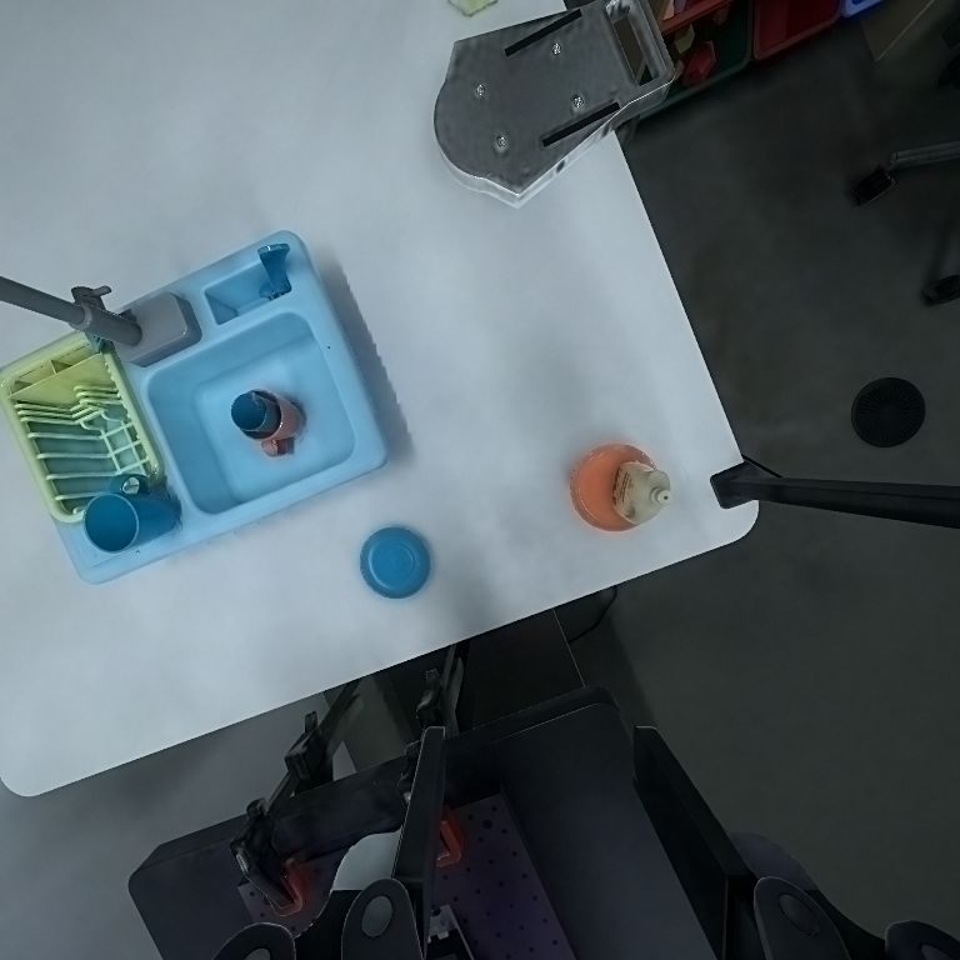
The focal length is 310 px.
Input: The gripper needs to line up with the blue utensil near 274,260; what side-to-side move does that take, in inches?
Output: left by 8.8
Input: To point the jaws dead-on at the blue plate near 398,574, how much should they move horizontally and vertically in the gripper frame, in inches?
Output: left by 5.2, down by 2.3
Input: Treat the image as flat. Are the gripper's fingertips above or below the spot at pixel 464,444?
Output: below
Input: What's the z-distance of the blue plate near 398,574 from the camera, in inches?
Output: 16.8
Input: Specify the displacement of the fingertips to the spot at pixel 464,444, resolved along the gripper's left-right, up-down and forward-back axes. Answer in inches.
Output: left by 1.6, up by 4.8, forward by 12.5
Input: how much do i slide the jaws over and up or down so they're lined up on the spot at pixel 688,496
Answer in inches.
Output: right by 9.8, up by 2.1
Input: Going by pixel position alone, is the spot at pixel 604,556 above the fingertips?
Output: yes
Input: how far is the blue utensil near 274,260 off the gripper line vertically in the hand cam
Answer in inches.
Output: up by 11.6
